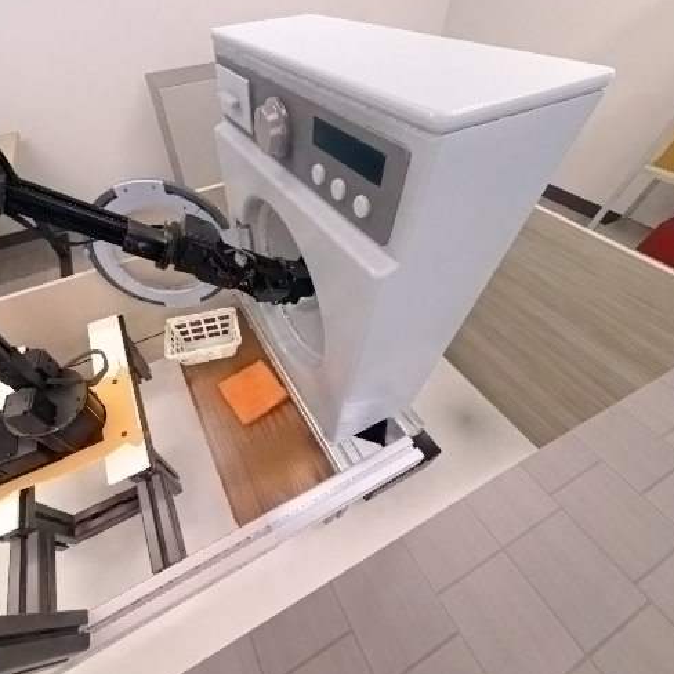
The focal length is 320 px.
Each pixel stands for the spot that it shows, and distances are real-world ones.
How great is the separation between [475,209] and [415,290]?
7.1 centimetres

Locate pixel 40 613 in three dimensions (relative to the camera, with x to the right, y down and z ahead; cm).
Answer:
(-30.2, 27.7, 25.7)

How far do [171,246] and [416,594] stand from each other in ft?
4.459

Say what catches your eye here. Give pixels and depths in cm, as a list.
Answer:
- washing machine dial [265,115]: 27.9 cm
- orange cloth [250,401]: 56.5 cm
- white plastic basket [195,348]: 62.7 cm
- washing machine soap drawer [238,91]: 33.8 cm

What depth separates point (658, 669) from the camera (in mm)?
1172

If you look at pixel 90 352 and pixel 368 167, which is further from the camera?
pixel 90 352

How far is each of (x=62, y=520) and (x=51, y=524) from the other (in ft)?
0.110

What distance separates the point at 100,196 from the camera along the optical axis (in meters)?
0.388

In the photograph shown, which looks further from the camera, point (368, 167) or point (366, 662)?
point (366, 662)

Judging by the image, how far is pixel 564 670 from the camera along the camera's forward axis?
1118 mm

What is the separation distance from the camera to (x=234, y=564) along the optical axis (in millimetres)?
388

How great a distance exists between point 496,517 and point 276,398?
1.186m

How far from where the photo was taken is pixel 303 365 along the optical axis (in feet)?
1.695

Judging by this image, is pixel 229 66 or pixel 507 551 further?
pixel 507 551

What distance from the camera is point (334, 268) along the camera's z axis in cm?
28.9

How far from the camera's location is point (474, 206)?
250 millimetres

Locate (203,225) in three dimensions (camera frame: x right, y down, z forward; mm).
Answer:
(-134, -107, 277)

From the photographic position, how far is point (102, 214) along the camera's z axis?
9.28 inches
